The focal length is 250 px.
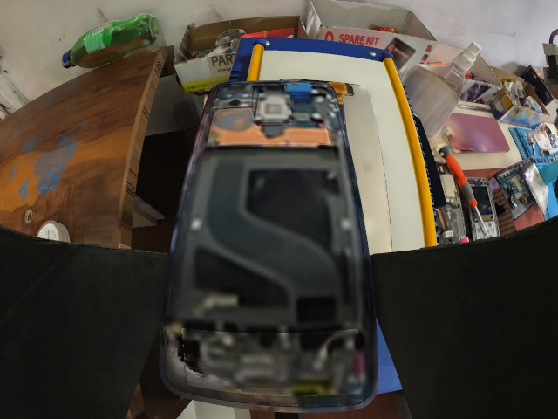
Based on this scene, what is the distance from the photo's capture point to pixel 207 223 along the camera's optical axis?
0.092 m

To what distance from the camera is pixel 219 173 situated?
0.337 ft

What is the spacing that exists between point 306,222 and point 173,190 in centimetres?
84.0

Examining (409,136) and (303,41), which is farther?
(303,41)

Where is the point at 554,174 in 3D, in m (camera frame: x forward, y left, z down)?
(0.251, -0.520, -0.067)

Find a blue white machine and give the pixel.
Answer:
(386, 99)

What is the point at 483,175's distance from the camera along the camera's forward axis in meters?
0.276

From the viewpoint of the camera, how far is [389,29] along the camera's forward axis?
0.986ft

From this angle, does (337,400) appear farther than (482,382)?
Yes

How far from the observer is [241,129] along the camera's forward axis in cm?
11.4

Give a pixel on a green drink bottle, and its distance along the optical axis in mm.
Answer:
(100, 51), 225 mm

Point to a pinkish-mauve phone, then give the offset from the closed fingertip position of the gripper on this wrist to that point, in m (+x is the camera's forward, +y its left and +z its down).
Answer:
(487,137), offset (0.207, -0.347, -0.133)

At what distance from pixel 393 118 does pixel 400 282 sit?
14.5cm

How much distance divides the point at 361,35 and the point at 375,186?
0.231 m

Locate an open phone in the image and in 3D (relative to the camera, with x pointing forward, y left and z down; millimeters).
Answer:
[258,344], at (70, 7, 43)

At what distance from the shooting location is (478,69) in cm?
32.2

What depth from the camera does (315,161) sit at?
0.346 ft

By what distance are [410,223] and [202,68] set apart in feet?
0.964

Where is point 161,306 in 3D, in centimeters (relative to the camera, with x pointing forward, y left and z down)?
(7.4, 4.0, 3.3)

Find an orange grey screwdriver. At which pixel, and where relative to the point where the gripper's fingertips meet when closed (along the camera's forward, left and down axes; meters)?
[469, 194], offset (0.143, -0.226, -0.033)

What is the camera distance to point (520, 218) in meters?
0.256

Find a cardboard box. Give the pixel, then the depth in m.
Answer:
[505,107], 0.290 m
